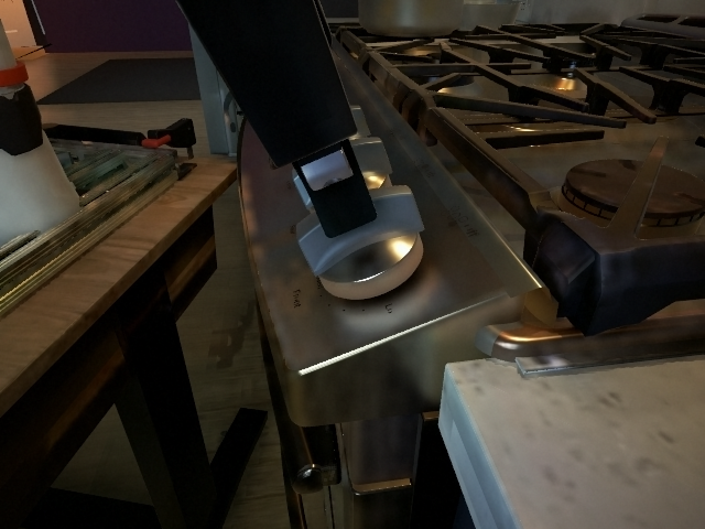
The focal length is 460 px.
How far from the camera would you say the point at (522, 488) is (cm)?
13.8

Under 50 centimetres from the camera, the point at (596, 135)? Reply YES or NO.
YES

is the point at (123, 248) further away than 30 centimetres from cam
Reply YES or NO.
YES

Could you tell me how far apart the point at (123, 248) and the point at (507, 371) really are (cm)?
49.5

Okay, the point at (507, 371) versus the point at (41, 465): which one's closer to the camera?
point at (507, 371)

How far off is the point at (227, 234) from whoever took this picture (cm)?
209.4

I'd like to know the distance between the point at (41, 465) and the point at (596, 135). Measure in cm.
56.2

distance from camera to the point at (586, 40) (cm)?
67.4

